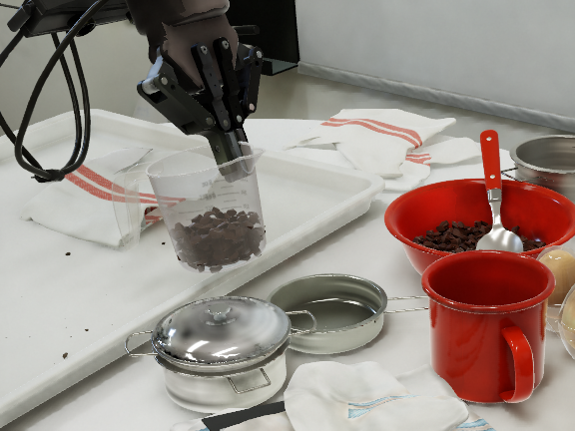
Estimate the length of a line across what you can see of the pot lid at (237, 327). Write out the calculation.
Actual size ≈ 9.5 cm
Opposite edges: (152, 337), (288, 322)
Size in pixels = √((288 - 152)² + (337 - 322)²) = 137 px
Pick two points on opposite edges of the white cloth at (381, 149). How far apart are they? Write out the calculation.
Actual size ≈ 21.4 cm
Opposite edges: (284, 149), (478, 149)
Size in pixels = 478 - 284 = 194 px
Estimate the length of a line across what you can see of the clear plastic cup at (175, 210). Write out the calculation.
Actual size ≈ 11.9 cm
Opposite edges: (114, 215), (260, 205)
Size in pixels = √((260 - 114)² + (215 - 205)²) = 146 px
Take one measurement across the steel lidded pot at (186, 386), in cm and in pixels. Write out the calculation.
Actual size ≈ 8.5 cm
Opposite edges: (164, 387), (286, 370)
Size in pixels = √((286 - 164)² + (387 - 370)²) = 123 px
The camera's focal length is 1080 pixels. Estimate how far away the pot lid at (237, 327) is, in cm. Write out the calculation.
Depth = focal length · actual size / size in pixels = 1080 · 9.5 / 137 = 74.9 cm
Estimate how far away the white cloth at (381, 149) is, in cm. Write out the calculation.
Depth = focal length · actual size / size in pixels = 1080 · 21.4 / 194 = 119.1 cm
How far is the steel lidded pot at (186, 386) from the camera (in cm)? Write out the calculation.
Depth = focal length · actual size / size in pixels = 1080 · 8.5 / 123 = 74.6 cm
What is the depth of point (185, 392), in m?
0.738
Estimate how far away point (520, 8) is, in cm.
175.1
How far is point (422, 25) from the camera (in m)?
1.890
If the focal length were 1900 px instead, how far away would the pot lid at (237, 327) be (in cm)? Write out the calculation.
Depth = focal length · actual size / size in pixels = 1900 · 9.5 / 137 = 131.8 cm
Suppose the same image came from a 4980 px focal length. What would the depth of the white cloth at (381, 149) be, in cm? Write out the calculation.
Depth = focal length · actual size / size in pixels = 4980 · 21.4 / 194 = 549.3 cm
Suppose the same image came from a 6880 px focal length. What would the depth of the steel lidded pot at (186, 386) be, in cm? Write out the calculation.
Depth = focal length · actual size / size in pixels = 6880 · 8.5 / 123 = 475.4 cm
